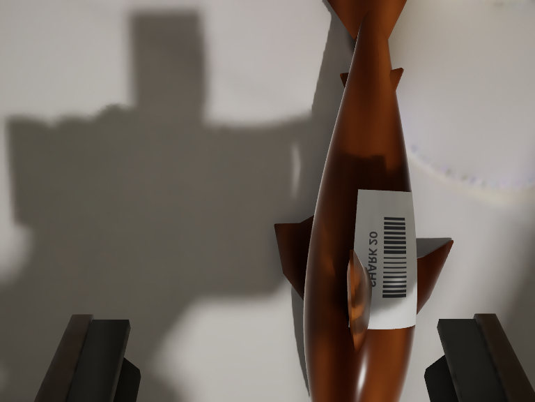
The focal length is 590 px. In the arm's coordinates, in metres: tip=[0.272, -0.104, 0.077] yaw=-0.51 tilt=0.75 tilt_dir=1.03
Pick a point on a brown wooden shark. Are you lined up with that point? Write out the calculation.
Brown wooden shark: at (365, 169)
Where the gripper would land if lowered straight down: (270, 296)
Gap right in the picture ≈ 0.029 m
Gap up in the picture ≈ 0.042 m
Picture right, in the arm's axes = (cos(yaw), sin(yaw)) = (cos(-0.51), sin(-0.51)) = (0.873, -0.488)
Picture up, in the arm's axes = (-sin(yaw), cos(yaw)) = (0.488, 0.873)
Move = gap right × picture right + gap up × picture up = 0.029 × (0.873, -0.488) + 0.042 × (0.488, 0.873) = (0.046, 0.023) m
Goal = tip + move = (0.272, -0.104) + (0.046, 0.023) = (0.318, -0.081) m
Distance to move = √(0.046² + 0.023²) = 0.051 m
Lined up (within 0.02 m)? 0.051 ≥ 0.02, so no
